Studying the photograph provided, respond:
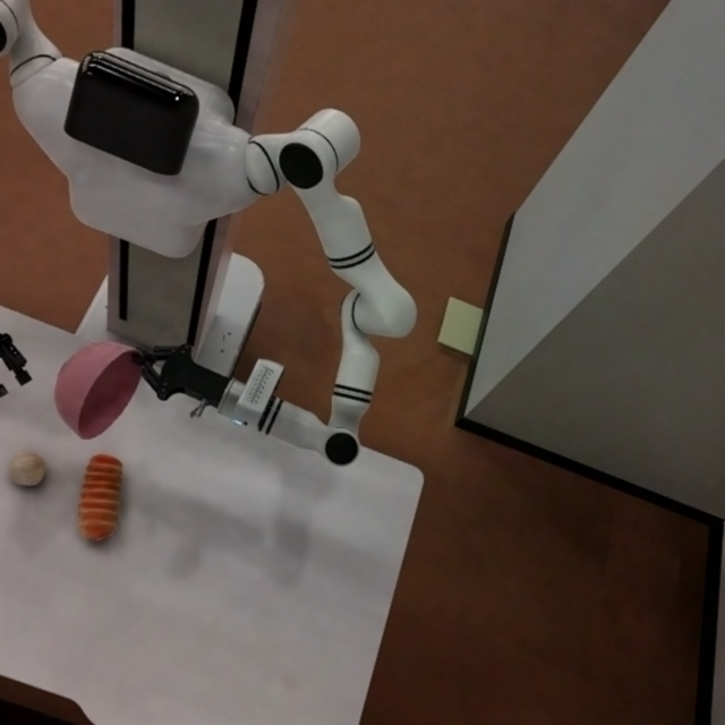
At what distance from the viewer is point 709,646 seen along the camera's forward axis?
2.363 m

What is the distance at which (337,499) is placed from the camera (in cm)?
152.2

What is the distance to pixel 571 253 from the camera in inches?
80.52

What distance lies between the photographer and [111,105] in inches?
39.94

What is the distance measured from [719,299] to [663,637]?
1.156 meters

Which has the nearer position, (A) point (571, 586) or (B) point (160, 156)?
(B) point (160, 156)

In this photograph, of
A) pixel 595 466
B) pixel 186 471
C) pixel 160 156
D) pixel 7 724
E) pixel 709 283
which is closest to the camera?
pixel 160 156

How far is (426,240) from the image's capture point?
2.786m

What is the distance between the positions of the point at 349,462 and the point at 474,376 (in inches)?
53.82

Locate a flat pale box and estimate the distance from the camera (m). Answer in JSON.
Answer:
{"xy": [465, 316], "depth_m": 2.673}

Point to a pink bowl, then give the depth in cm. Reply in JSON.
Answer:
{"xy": [90, 386], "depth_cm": 111.2}

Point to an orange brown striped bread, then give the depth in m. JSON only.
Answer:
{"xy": [95, 500], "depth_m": 1.364}

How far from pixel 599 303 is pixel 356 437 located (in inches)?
33.39

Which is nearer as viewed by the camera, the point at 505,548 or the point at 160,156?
the point at 160,156

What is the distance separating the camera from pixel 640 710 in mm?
2274

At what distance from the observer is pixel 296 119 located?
9.397 ft

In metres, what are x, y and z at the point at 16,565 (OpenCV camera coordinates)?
(-0.558, 0.328, 1.330)

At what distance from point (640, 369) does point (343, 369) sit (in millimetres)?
1041

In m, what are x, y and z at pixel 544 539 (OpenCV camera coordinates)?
(0.534, 0.520, 2.421)

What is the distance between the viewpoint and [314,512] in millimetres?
1500
